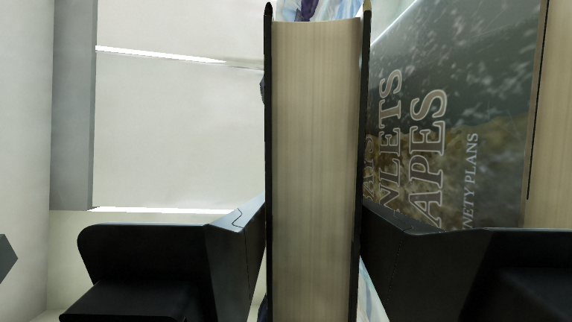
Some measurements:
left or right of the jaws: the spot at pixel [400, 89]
Right
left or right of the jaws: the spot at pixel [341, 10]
Right
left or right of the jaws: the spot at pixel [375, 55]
Right
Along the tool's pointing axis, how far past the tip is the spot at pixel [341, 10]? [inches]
12.3 inches
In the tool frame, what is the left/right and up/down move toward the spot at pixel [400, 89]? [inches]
2.5 inches right; 2.7 inches up
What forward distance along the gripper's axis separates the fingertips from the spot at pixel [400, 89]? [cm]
1.9 centimetres
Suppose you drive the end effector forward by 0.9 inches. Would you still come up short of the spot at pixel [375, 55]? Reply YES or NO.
YES
